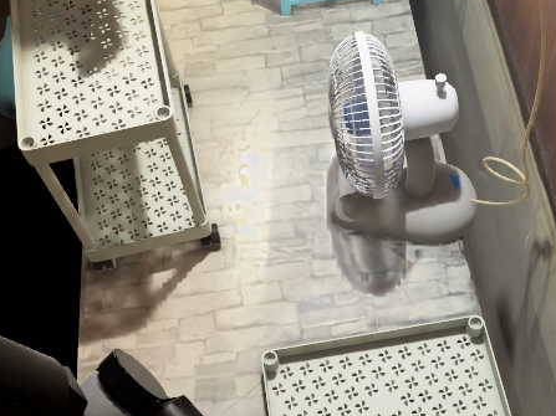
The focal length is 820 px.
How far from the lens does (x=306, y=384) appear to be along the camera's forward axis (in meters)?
0.951

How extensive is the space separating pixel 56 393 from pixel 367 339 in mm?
415

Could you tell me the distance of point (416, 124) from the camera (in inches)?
36.41

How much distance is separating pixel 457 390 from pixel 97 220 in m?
0.490

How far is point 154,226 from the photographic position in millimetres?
1042

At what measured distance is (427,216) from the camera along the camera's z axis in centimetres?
101.1

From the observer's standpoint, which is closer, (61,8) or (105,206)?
(61,8)

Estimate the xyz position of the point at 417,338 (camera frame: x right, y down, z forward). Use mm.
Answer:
(165, 155, 967)

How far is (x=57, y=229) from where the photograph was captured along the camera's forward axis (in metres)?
1.365

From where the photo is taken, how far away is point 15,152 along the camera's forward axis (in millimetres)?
1455

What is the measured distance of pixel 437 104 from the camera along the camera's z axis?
919 mm

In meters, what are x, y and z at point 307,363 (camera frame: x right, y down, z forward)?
(0.035, 0.183, 0.965)

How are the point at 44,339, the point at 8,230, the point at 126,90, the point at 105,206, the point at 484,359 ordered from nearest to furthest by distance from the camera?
the point at 126,90 → the point at 484,359 → the point at 105,206 → the point at 44,339 → the point at 8,230

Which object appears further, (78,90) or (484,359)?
(484,359)

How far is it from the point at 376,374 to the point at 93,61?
475 mm

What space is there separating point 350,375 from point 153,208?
32.8 cm

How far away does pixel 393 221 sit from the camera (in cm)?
102.4
